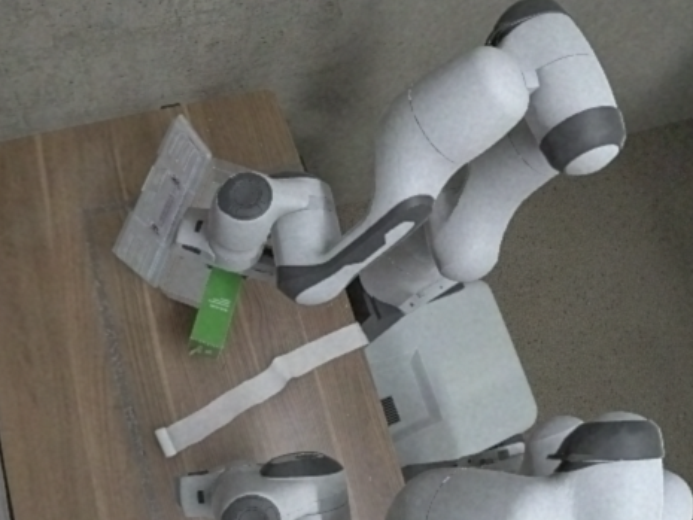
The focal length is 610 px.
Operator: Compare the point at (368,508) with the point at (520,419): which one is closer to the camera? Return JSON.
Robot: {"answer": "point at (368,508)"}
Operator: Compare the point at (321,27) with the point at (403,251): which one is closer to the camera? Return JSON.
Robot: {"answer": "point at (403,251)"}
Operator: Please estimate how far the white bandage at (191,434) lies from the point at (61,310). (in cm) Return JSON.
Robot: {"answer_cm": 35.1}
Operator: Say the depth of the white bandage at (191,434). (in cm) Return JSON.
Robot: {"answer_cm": 107.2}
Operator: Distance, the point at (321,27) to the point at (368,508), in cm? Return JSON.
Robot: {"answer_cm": 98.7}
